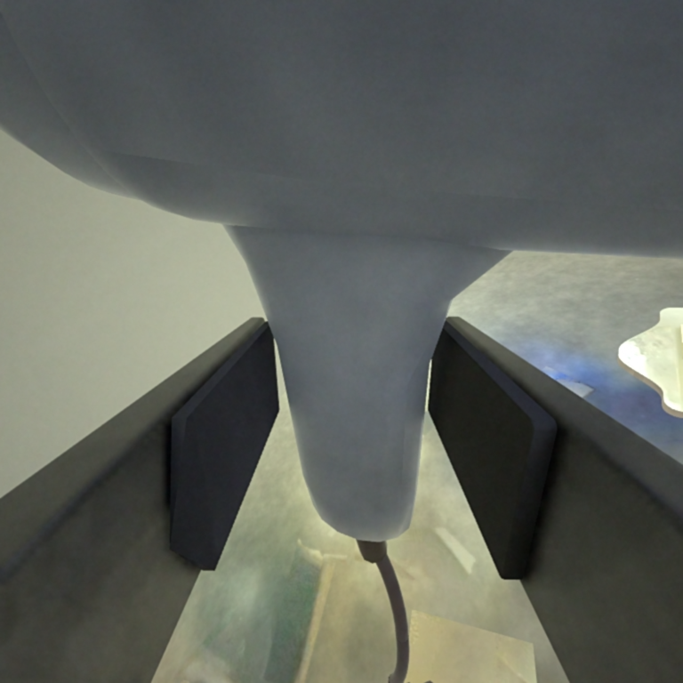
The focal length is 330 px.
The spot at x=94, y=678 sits 1.2in from the camera.
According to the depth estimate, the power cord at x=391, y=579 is 5.6in from the camera.
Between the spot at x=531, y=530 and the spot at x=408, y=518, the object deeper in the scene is the spot at x=408, y=518.
